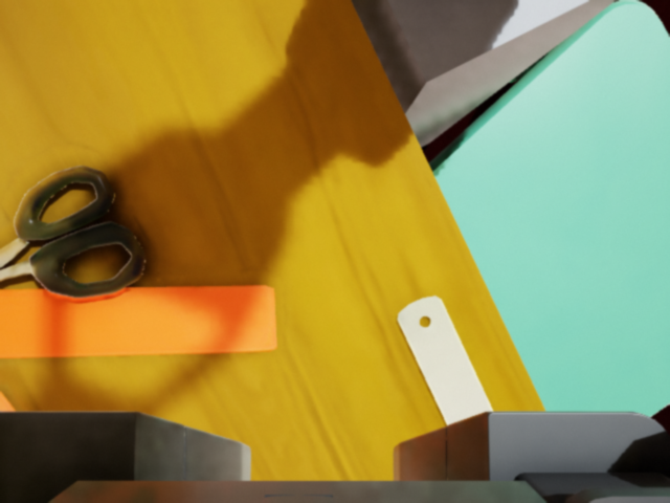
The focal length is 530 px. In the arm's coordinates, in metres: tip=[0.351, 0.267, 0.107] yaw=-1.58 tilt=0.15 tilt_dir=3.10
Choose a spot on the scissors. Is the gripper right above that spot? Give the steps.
Scissors: pixel (48, 268)
Spot straight below the gripper: (329, 339)
Offset right in the picture ~ -0.147 m
Offset up in the picture ~ 0.041 m
Picture right, in the arm's axes = (cos(yaw), sin(yaw)) = (cos(-1.58), sin(-1.58)) = (-0.009, -1.000)
Picture up, in the arm's axes = (-sin(yaw), cos(yaw)) = (1.000, -0.009)
Move = offset right * picture right + offset up * picture up = -0.147 * (-0.009, -1.000) + 0.041 * (1.000, -0.009) = (0.042, 0.147) m
Goal = tip + move = (0.351, 0.267) + (0.042, 0.147) = (0.393, 0.414) m
Distance to move = sqrt(0.042**2 + 0.147**2) = 0.153 m
Lined up (within 0.02 m)? 0.153 >= 0.02, so no
